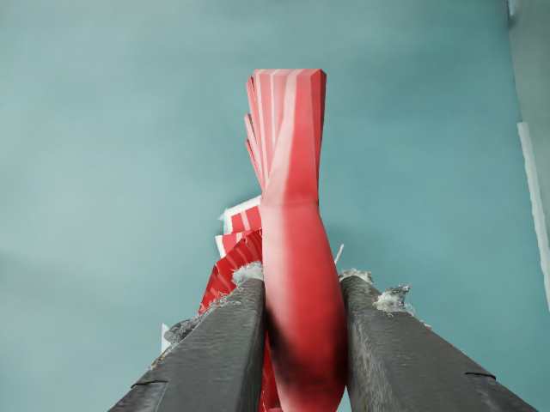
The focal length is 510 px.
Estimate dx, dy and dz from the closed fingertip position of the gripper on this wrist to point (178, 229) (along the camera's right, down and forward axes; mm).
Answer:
(-111, 9, 456)

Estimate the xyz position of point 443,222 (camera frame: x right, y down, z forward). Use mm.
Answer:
(191, 19, 571)

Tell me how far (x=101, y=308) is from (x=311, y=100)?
49.1cm

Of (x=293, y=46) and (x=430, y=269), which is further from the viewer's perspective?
(x=293, y=46)

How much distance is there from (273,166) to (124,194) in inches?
19.43

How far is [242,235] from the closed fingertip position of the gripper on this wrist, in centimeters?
42.7

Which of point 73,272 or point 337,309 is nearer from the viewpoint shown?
point 337,309

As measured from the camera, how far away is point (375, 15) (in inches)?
25.15

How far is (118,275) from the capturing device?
53.9 cm

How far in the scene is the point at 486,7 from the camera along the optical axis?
2.131 ft

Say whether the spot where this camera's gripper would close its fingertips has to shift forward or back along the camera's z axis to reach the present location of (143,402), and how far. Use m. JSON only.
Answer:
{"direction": "back", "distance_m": 0.042}

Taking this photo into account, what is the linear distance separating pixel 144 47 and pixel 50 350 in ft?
1.183

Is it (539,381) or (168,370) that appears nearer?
(168,370)

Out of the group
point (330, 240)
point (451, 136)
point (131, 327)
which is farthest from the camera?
point (451, 136)

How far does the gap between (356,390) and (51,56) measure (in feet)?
2.054

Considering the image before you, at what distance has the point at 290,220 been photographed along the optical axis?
8.8 cm

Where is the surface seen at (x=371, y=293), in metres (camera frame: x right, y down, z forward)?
(0.017, 0.015, 0.087)

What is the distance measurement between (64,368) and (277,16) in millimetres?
472

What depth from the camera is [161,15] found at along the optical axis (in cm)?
62.5

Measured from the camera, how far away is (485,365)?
53.2 cm

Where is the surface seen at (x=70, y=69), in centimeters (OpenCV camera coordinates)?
(-24.3, -16.3, 60.0)

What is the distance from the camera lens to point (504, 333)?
1.777 feet

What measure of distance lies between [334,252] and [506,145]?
0.247 meters

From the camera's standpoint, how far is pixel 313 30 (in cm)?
62.9

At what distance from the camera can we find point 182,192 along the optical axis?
56.6 cm

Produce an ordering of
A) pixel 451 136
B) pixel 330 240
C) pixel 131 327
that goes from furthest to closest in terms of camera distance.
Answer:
pixel 451 136
pixel 330 240
pixel 131 327

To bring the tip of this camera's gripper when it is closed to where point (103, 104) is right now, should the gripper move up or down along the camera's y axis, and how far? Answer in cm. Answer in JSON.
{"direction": "up", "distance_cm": 13.6}
